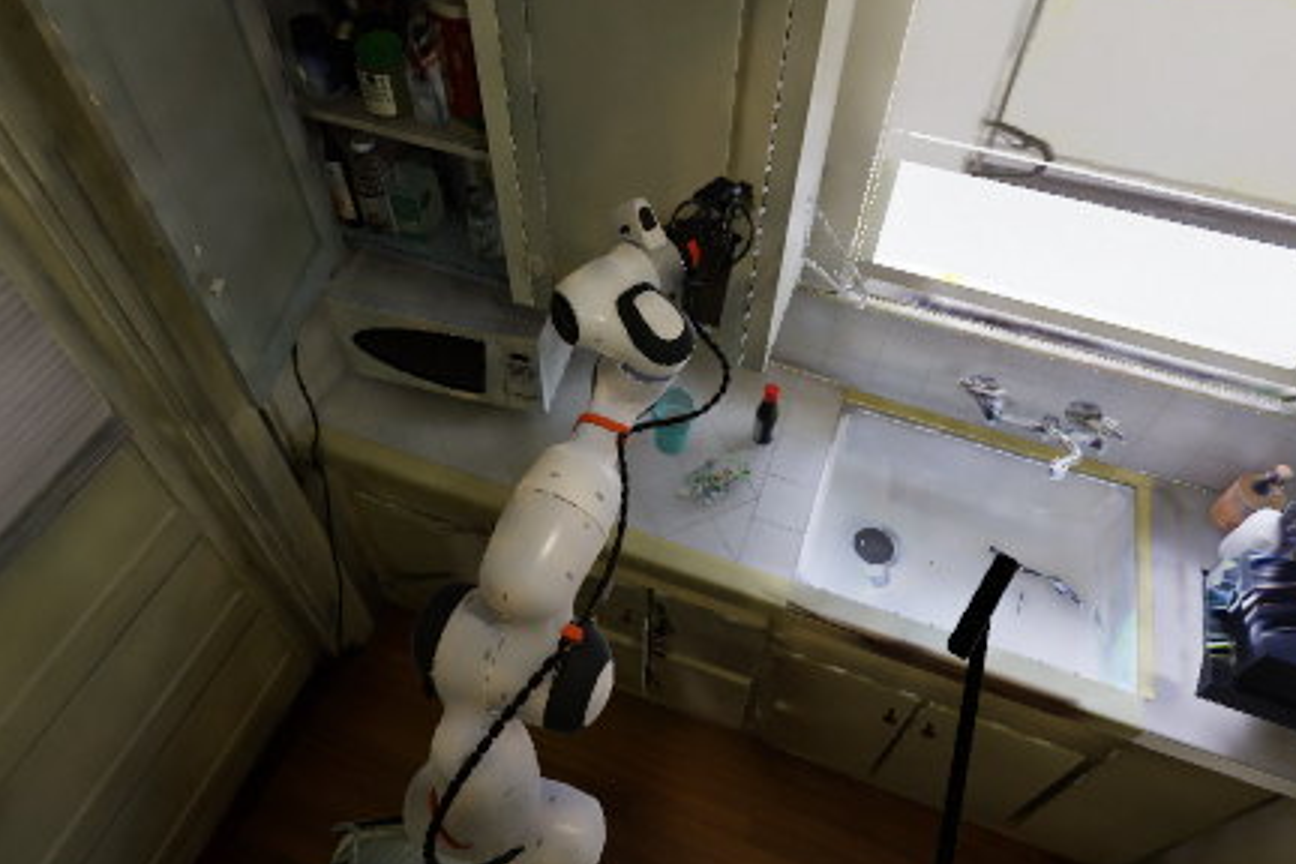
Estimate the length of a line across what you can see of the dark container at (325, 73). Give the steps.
Actual size ≈ 13.7 cm
Edges: (304, 15), (327, 98)
Size in the image = √((327 - 304)² + (98 - 15)²) = 86 px
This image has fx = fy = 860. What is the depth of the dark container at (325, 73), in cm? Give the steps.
Depth = focal length × actual size / size in the image = 860 × 13.7 / 86 = 137.0 cm
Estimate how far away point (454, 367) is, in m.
1.79
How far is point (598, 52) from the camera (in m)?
1.17
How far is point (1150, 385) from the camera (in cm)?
165.0
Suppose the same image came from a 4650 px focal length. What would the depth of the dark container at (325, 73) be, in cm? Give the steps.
Depth = focal length × actual size / size in the image = 4650 × 13.7 / 86 = 740.8 cm
